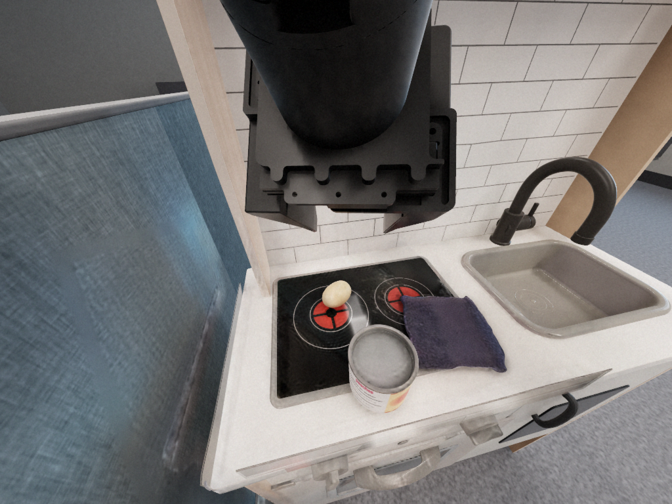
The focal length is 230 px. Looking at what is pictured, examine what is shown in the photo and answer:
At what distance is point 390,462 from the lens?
0.32 m

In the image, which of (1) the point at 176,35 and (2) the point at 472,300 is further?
(2) the point at 472,300

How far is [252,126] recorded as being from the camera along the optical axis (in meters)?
0.13

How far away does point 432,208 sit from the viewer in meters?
0.11

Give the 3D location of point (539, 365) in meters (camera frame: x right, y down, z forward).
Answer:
(0.232, 0.129, 0.256)

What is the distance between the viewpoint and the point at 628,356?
0.857 feet

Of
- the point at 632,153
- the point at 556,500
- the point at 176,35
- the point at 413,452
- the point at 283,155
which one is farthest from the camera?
the point at 556,500

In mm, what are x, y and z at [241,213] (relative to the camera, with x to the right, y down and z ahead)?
(-108, -44, 257)

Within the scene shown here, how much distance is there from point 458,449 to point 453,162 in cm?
48.7

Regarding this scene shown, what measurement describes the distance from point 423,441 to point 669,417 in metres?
1.09

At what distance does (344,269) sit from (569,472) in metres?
0.90

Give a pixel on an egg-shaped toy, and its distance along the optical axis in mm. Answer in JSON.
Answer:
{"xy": [338, 289], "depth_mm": 308}

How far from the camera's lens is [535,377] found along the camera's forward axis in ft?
0.81

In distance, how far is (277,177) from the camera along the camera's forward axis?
98mm

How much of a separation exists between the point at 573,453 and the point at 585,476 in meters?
0.05

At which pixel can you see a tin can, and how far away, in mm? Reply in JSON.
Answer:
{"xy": [360, 393], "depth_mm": 211}

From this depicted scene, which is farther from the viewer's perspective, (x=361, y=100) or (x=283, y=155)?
(x=283, y=155)

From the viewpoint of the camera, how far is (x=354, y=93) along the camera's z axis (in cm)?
6.5

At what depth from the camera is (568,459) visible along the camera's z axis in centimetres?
65.2

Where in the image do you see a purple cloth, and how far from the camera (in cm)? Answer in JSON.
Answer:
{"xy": [464, 340], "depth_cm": 27.1}
